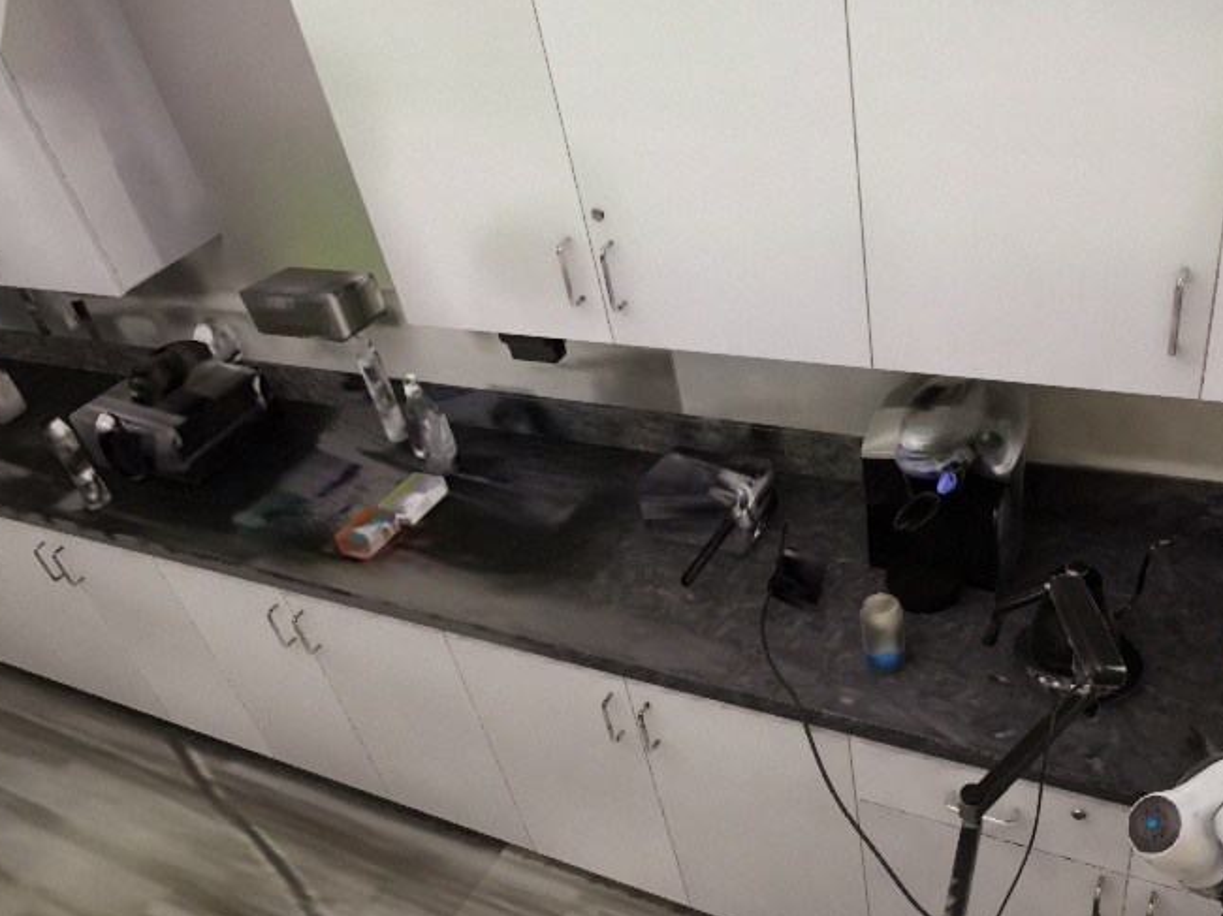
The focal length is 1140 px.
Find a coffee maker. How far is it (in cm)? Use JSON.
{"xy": [934, 486], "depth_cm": 179.3}
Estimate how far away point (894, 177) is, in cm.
148.9
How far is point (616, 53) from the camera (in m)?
1.563
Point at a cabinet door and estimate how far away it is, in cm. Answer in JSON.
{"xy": [281, 642], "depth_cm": 253.8}
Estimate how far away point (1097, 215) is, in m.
1.397
